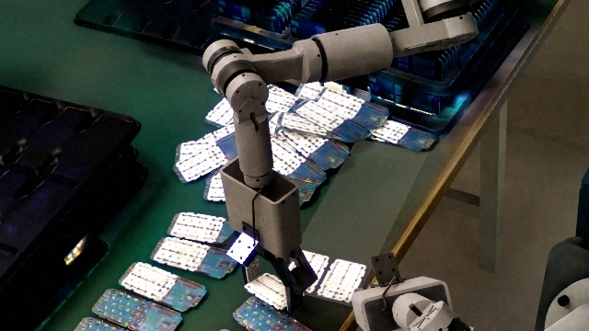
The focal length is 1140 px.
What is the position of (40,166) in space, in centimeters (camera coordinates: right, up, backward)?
(-35.6, -0.2, -160.1)

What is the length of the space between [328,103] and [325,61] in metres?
0.47

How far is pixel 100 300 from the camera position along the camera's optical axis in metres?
1.54

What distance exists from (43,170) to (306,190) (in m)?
0.37

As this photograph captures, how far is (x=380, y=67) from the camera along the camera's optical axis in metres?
1.34

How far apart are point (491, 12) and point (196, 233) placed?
23.44 inches

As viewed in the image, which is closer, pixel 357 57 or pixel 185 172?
pixel 357 57

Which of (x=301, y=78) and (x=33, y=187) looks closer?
(x=301, y=78)

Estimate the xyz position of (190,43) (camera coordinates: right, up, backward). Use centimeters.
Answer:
(-17.8, 20.9, -195.4)

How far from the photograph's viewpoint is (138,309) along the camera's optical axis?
1517mm

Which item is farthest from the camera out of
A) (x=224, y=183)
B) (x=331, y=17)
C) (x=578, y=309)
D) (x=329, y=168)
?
(x=331, y=17)

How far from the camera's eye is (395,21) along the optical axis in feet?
5.81

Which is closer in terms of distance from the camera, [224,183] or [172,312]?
[224,183]

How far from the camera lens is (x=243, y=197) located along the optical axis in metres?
1.36

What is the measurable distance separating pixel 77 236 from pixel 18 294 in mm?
125

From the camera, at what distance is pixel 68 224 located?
1590 mm

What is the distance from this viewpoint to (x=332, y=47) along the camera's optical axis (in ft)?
4.30

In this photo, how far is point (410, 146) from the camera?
1.71 m

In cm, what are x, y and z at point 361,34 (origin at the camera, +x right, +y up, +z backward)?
(7.8, 15.3, -132.8)

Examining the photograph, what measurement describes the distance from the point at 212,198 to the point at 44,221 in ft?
0.86

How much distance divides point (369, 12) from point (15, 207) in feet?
2.06

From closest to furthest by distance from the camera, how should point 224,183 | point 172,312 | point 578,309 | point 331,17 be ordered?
1. point 578,309
2. point 224,183
3. point 172,312
4. point 331,17

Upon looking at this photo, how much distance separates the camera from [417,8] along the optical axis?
1374 millimetres
